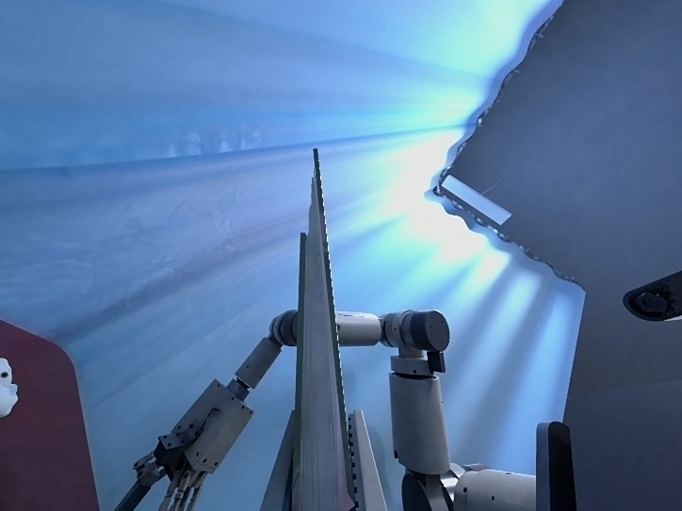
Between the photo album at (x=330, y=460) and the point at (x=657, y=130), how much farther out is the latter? 36.9 inches
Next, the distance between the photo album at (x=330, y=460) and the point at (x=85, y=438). 22.9 inches
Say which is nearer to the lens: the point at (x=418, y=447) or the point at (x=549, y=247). the point at (x=418, y=447)
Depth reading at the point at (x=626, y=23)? 37.9 inches
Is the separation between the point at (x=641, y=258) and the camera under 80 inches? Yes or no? yes
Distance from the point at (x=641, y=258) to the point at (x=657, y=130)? 24.8 inches
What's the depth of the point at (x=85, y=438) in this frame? 14.2 inches
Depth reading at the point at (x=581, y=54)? 42.1 inches
